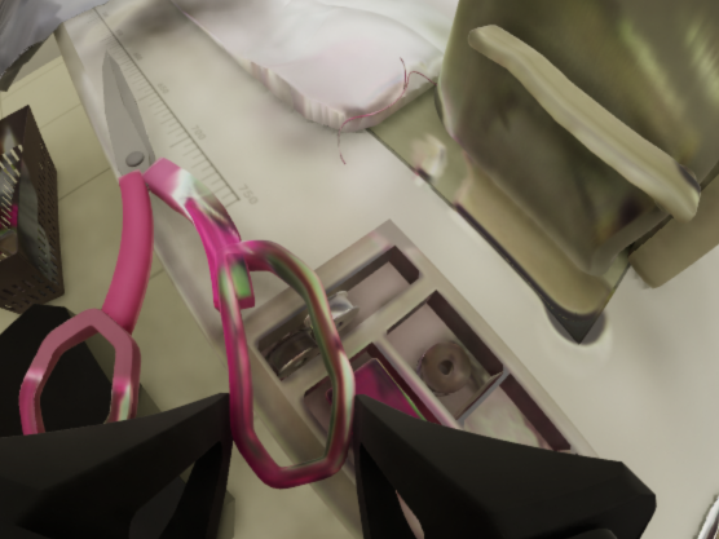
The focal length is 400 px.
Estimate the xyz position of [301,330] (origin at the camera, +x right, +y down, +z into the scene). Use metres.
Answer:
(-0.020, 0.022, 0.139)

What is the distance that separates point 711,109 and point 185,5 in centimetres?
32.7

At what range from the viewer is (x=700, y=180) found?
108 millimetres

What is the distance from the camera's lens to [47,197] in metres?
0.88

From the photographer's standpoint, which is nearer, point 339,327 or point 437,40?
point 339,327

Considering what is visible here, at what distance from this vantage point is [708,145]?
0.10 m

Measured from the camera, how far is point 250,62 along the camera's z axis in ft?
0.63

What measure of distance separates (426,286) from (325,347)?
0.206ft

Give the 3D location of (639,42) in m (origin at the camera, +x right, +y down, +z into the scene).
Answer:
(0.104, -0.077, 0.101)

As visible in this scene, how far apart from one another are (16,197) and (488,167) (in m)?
1.44

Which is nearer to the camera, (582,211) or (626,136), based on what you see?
(626,136)

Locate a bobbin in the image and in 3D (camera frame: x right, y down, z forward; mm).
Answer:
[459,376], at (40, 42, 148)

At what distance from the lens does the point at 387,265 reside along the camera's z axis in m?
0.17

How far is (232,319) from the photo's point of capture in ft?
0.34

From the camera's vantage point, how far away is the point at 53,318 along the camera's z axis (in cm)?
60.6

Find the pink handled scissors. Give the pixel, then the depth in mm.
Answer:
[230, 252], 114 mm

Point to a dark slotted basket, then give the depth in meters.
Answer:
(17, 278), 0.676 meters

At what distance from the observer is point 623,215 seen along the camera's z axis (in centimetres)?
14.0

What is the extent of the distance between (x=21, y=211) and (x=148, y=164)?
0.88 m

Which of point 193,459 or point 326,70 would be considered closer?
point 193,459
